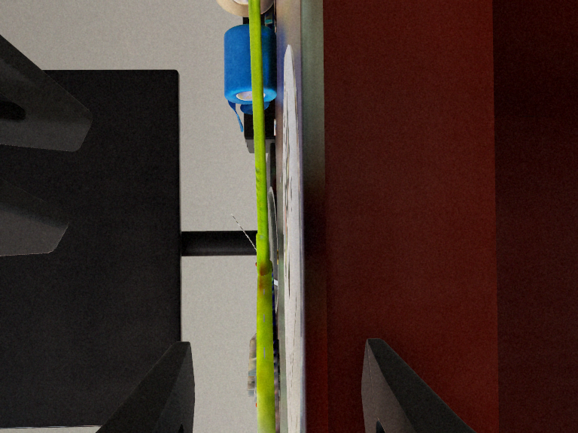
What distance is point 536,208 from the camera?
2.998 feet

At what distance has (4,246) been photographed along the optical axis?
0.130 metres

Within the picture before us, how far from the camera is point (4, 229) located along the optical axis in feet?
0.406

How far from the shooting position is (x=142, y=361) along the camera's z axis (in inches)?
30.21

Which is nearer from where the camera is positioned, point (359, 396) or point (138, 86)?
point (359, 396)

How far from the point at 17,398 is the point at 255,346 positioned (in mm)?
391

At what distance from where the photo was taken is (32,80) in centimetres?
13.4

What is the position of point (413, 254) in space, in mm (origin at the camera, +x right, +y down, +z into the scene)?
(29, 9, 134)

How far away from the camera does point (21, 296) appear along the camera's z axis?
2.505ft

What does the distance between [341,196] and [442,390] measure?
0.167ft

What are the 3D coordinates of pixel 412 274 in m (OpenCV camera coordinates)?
(0.029, 0.014, 0.134)

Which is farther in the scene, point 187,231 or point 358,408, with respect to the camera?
point 187,231

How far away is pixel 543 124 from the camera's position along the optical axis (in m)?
0.915

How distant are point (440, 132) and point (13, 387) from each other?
0.784m

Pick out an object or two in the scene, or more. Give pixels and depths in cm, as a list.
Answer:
- thin flat disc (288,284): 16.3 cm

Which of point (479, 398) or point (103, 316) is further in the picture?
point (103, 316)

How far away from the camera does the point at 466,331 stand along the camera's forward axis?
0.439 ft

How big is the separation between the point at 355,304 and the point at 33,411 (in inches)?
29.94
